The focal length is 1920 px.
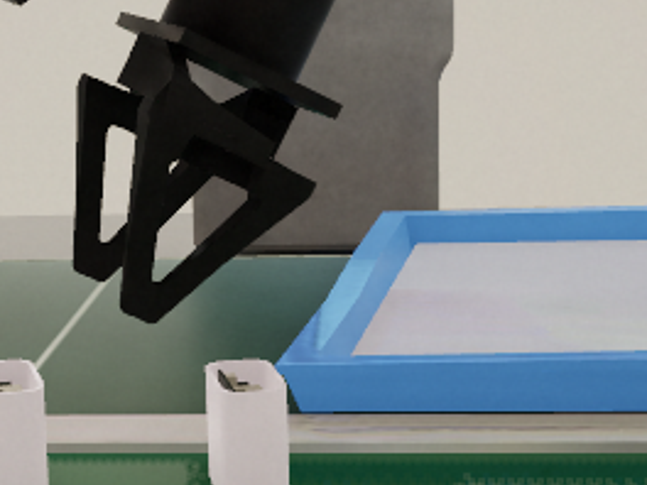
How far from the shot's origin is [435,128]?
127.4cm

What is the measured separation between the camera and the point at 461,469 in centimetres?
76.1

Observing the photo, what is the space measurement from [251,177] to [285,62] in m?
0.052

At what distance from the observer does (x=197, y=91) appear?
26.34 inches

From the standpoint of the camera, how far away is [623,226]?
114.8cm

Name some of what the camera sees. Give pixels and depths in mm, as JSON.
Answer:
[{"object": "white charger", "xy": [15, 478], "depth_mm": 720}]

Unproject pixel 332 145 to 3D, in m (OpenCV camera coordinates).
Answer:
(0.005, -0.064, 1.274)

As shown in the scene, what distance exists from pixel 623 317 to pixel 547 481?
22.4 cm

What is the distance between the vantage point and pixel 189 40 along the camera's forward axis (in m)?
0.671

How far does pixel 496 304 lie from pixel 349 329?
0.110 meters

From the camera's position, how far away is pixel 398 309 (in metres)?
0.980

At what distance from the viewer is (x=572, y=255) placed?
1.106 meters

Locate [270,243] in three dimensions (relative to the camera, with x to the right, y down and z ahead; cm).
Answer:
(-3.5, 0.1, 128.7)

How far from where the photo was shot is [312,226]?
1.285 m

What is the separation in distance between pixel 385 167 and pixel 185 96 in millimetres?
616
